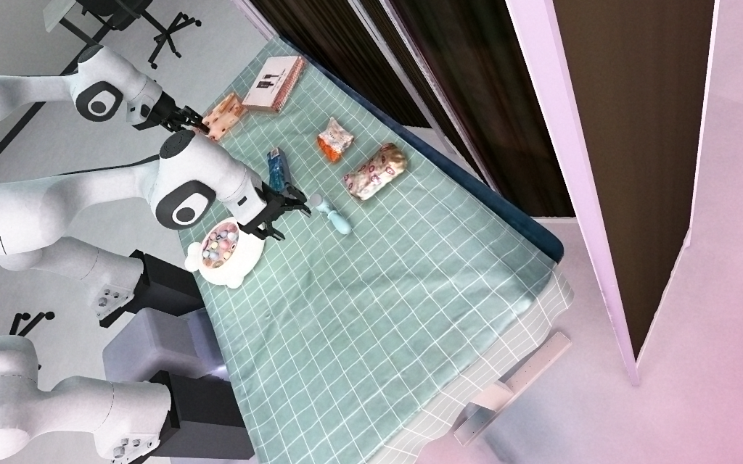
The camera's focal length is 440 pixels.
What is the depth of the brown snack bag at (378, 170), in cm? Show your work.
Physical size ~ 15.7 cm
Edges: (350, 193), (402, 152)
Apparent size = sqrt((402 - 350)**2 + (193 - 152)**2) = 66 px
Distance = focal length * physical size / apparent size = 440 * 15.7 / 66 = 104.7 cm
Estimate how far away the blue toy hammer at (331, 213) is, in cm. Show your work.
Physical size ~ 13.0 cm
Edges: (311, 195), (350, 230)
Apparent size = sqrt((350 - 311)**2 + (230 - 195)**2) = 52 px
Distance = focal length * physical size / apparent size = 440 * 13.0 / 52 = 110.0 cm
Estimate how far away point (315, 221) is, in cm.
113.3
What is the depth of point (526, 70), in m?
0.892
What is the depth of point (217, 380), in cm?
133.9
